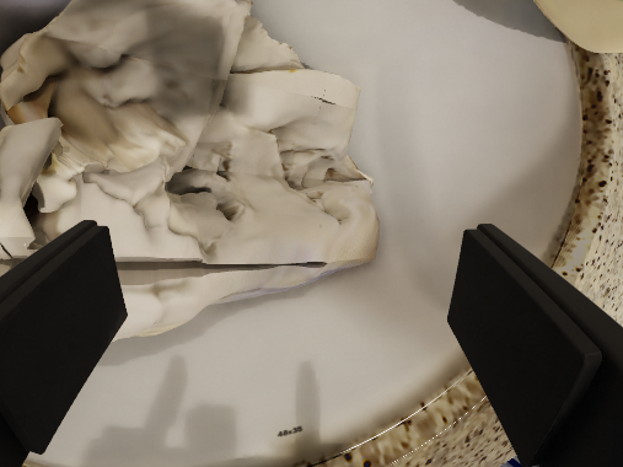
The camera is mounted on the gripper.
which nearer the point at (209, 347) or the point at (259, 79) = The point at (259, 79)
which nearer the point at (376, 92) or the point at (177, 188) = The point at (177, 188)
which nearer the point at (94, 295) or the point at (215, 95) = The point at (94, 295)
